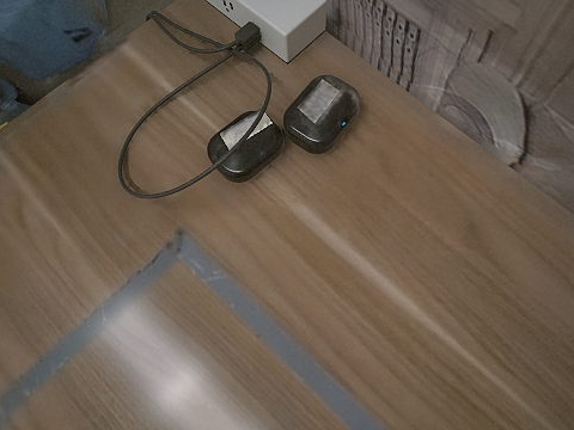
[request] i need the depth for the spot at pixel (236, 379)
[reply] It's 33.2 cm away.
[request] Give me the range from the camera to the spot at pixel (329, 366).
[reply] Roughly 33.0 cm from the viewpoint.
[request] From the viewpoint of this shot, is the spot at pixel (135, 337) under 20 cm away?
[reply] No
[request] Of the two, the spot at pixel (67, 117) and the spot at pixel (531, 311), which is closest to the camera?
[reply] The spot at pixel (531, 311).
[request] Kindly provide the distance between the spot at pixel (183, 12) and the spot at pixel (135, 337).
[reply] My estimate is 35.2 cm.
